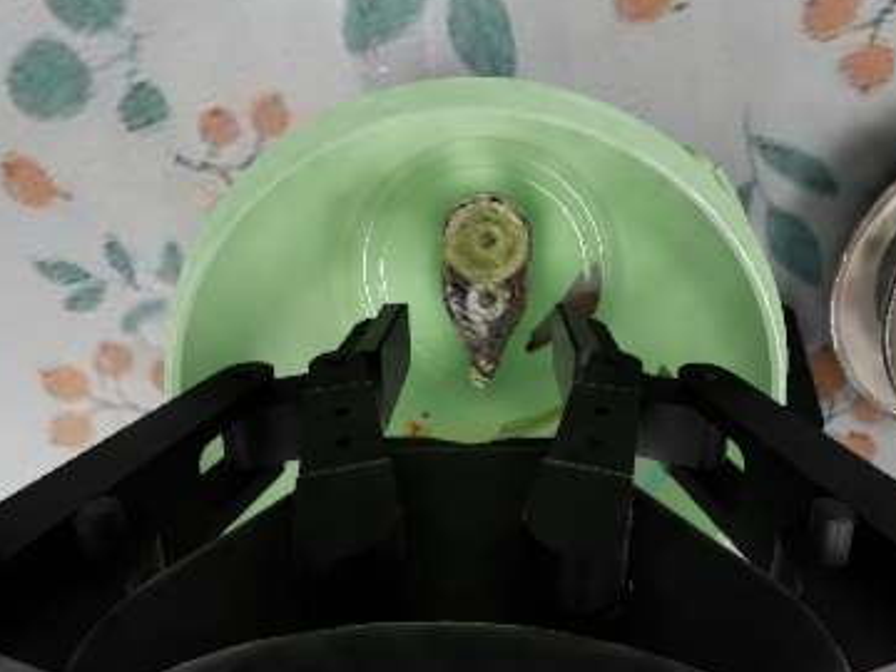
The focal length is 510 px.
Seen from the camera, the correction tape dispenser at (471,270) lies at a depth of 0.214 meters.
To grasp the correction tape dispenser at (471,270), the gripper must open about 0.038 meters.
The actual length of the correction tape dispenser at (471,270) is close to 0.088 meters.
